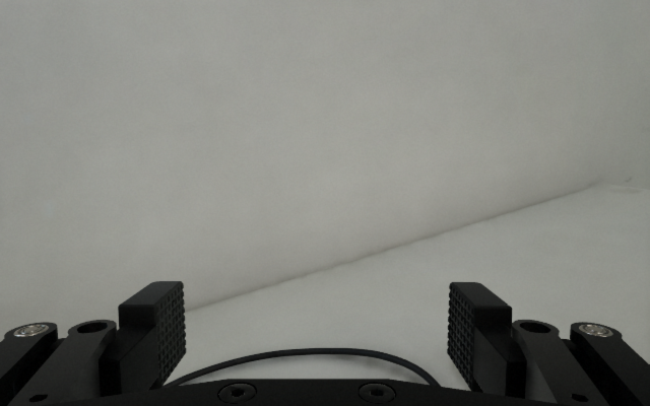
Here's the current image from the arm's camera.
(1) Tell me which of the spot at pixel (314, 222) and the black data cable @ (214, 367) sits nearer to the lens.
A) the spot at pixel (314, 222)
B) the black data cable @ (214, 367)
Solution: B
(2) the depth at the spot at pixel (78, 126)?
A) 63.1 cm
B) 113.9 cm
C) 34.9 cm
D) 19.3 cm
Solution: C
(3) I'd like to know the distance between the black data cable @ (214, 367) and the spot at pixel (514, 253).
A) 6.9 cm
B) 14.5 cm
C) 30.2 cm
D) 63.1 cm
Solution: C
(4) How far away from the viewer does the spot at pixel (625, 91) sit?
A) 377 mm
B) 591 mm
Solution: B
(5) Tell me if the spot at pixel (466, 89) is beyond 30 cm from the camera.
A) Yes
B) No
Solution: A
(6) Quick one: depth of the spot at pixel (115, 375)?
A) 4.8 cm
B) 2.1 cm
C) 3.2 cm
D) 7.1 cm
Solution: D
